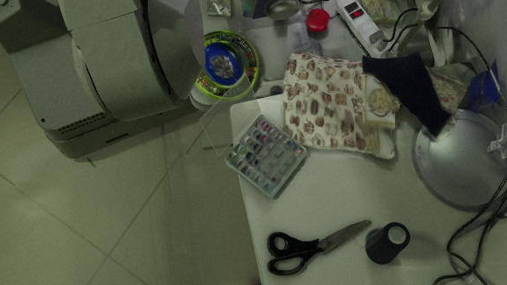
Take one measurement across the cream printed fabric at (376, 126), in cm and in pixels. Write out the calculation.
Physical size ≈ 15.0 cm
Endpoints: (374, 155), (380, 81)
Apparent size = √((380 − 374)² + (155 − 81)²) = 74 px
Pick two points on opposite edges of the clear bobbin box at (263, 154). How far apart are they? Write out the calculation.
Physical size ≈ 11.7 cm
Endpoints: (241, 137), (290, 175)
Apparent size = √((290 − 241)² + (175 − 137)²) = 62 px
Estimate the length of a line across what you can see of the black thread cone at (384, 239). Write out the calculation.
Physical size ≈ 5.0 cm
Endpoints: (376, 231), (398, 253)
Apparent size = √((398 − 376)² + (253 − 231)²) = 31 px
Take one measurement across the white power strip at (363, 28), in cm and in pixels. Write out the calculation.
Physical size ≈ 4.8 cm
Endpoints: (355, 35), (373, 21)
Apparent size = √((373 − 355)² + (35 − 21)²) = 23 px
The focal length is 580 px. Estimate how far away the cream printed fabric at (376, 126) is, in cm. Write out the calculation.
Depth = focal length × physical size / apparent size = 580 × 15.0 / 74 = 117.6 cm
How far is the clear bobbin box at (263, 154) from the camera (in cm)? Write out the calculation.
Depth = focal length × physical size / apparent size = 580 × 11.7 / 62 = 109.5 cm
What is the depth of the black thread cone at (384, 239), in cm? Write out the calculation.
Depth = focal length × physical size / apparent size = 580 × 5.0 / 31 = 93.5 cm
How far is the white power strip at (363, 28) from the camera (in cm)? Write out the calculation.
Depth = focal length × physical size / apparent size = 580 × 4.8 / 23 = 121.0 cm
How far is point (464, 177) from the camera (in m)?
1.08
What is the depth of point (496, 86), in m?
1.08
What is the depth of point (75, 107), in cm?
159.0
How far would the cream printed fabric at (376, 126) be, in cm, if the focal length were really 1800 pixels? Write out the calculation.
Depth = focal length × physical size / apparent size = 1800 × 15.0 / 74 = 364.9 cm
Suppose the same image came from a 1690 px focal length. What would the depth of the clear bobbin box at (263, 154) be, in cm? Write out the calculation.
Depth = focal length × physical size / apparent size = 1690 × 11.7 / 62 = 318.9 cm
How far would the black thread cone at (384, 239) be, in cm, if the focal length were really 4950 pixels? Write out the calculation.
Depth = focal length × physical size / apparent size = 4950 × 5.0 / 31 = 798.4 cm
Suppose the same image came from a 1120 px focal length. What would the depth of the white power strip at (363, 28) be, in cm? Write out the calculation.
Depth = focal length × physical size / apparent size = 1120 × 4.8 / 23 = 233.7 cm
